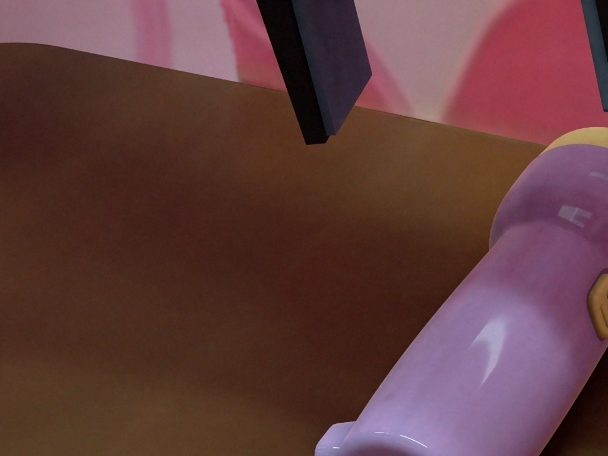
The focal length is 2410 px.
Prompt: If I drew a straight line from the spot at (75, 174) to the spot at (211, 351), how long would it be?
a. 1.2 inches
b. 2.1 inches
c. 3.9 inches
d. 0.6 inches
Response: c

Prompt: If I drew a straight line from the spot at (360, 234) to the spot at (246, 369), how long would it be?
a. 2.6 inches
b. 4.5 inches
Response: a

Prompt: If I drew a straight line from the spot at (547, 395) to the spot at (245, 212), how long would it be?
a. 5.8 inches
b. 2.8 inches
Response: a

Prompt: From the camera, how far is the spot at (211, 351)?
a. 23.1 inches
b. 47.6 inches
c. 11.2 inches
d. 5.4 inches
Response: a

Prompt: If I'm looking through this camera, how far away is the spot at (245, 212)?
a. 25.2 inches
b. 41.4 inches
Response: a

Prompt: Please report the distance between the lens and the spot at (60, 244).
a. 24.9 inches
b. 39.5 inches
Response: a

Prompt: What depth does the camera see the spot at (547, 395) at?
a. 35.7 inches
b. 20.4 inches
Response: b

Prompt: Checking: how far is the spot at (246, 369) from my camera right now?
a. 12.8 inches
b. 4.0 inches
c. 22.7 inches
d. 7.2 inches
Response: c

